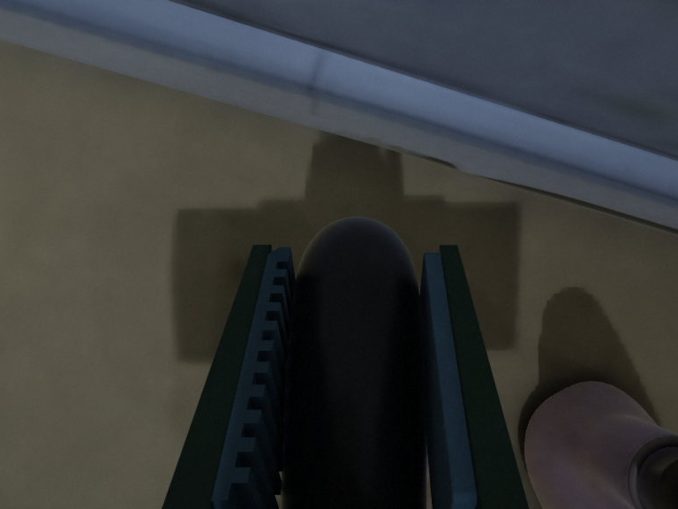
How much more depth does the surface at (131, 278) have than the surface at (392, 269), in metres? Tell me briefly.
Looks like 0.149 metres.

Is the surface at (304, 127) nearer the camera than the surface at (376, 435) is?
No.

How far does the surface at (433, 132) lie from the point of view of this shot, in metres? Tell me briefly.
The surface at (433, 132) sits about 0.172 metres away.

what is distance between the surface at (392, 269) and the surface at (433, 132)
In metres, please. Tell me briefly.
It's about 0.095 metres.

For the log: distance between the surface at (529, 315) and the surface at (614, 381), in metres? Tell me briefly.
That's roughly 0.060 metres.

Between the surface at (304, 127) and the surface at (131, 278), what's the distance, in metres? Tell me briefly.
Straight line: 0.109 metres.

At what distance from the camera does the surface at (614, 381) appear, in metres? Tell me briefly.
Its depth is about 0.248 metres.

